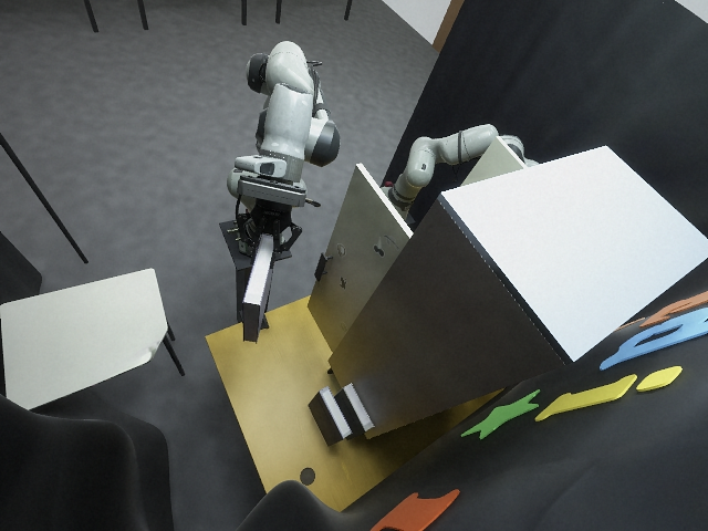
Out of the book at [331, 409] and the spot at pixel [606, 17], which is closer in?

book at [331, 409]

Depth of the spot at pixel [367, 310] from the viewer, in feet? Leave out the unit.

3.0

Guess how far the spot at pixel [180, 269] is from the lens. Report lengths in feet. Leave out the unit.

7.5

